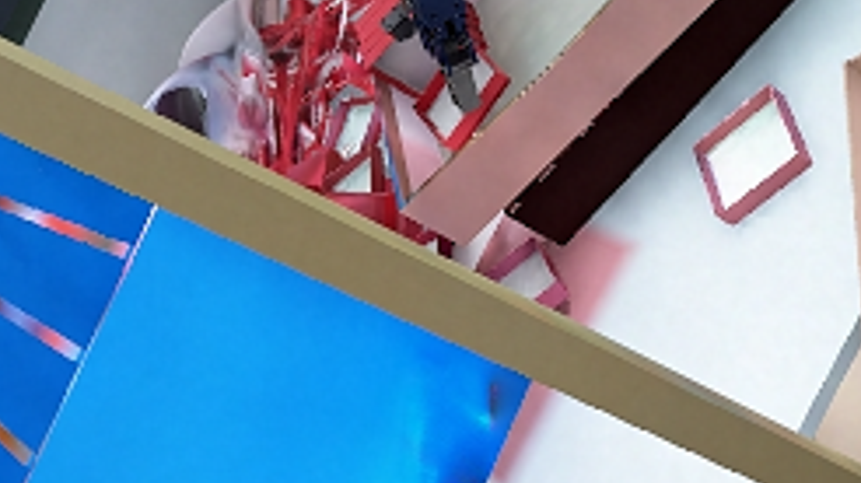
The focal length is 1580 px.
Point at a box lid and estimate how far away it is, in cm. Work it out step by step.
Position in the image: (733, 155)
Opposite edges: (707, 189), (794, 122)
Apparent size = √((794 - 707)² + (189 - 122)²) = 110 px
Actual size ≈ 9.9 cm
Distance = focal length × actual size / apparent size = 1580 × 9.9 / 110 = 142.2 cm
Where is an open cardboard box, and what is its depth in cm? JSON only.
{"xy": [586, 8], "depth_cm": 149.1}
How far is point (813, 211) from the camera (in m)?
1.284
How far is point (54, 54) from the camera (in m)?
3.106
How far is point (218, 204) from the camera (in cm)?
77.4
